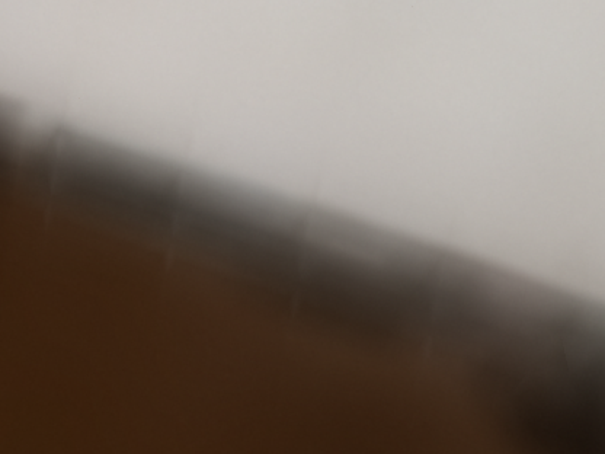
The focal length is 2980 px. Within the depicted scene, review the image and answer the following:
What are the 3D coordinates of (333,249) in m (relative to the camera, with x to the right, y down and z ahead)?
(0.025, 0.018, 2.338)

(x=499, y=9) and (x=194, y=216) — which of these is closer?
(x=499, y=9)

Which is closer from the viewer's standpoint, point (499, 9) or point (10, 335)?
point (499, 9)

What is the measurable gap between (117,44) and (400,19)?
0.846ft

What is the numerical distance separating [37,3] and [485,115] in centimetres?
40.8

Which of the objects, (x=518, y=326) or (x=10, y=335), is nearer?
(x=518, y=326)

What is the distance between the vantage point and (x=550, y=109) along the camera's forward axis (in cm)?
222.8

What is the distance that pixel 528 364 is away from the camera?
2.273 metres

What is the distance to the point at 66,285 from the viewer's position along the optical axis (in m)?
2.466

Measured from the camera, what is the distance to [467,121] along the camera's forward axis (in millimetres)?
2262

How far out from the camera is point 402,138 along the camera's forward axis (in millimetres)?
2292

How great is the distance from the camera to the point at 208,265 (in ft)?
7.860

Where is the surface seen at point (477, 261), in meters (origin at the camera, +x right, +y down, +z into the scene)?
(0.134, 0.026, 2.279)

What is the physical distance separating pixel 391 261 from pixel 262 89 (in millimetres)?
171

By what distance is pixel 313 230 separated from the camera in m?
2.344

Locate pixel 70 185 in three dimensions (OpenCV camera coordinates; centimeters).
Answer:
(-19.1, -3.4, 244.6)

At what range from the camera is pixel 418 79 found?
2276mm

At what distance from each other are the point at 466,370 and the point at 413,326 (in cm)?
5.4

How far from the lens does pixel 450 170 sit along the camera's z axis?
227.7 centimetres

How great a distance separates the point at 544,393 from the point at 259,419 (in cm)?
25.5

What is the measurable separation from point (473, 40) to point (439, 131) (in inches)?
3.04
